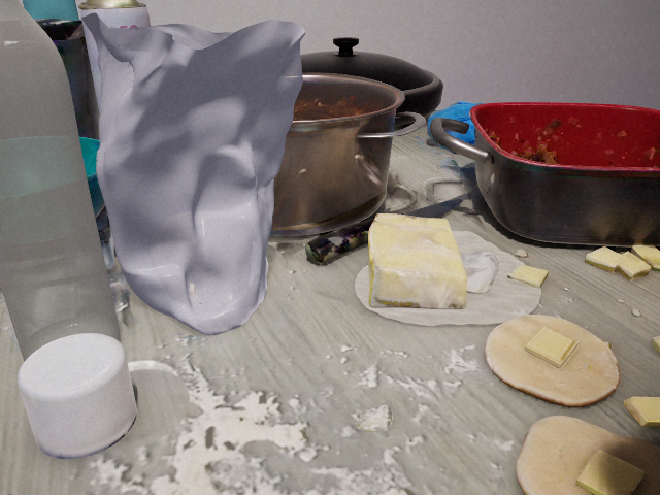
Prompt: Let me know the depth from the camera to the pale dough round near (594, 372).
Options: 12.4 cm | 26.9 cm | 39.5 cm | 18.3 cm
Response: 39.5 cm

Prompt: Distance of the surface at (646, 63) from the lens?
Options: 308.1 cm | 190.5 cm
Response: 190.5 cm

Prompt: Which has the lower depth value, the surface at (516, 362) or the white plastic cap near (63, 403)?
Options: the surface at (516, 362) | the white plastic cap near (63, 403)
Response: the white plastic cap near (63, 403)

